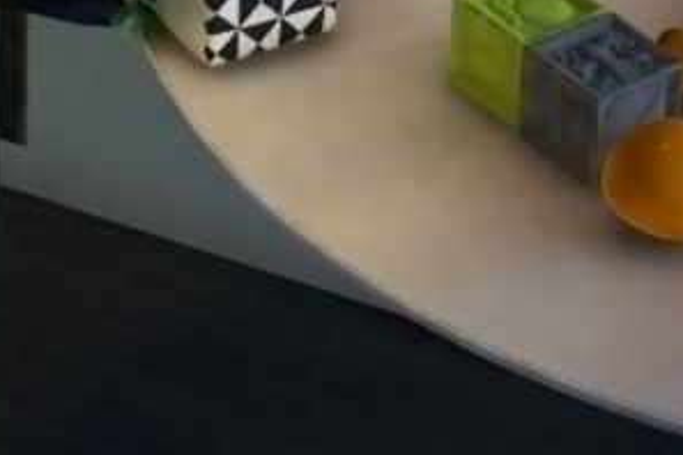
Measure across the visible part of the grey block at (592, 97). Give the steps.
Actual size ~ 7.6 cm
Edges: (547, 158), (641, 32)
Size in pixels = sqrt((641 - 547)**2 + (158 - 32)**2) = 157 px
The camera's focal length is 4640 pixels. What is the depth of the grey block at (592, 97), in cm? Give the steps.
Depth = focal length * actual size / size in pixels = 4640 * 7.6 / 157 = 224.6 cm
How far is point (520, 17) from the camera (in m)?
2.262
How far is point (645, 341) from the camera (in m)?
2.129
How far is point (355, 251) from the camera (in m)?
2.193
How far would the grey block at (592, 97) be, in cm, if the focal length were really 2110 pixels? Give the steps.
Depth = focal length * actual size / size in pixels = 2110 * 7.6 / 157 = 102.1 cm
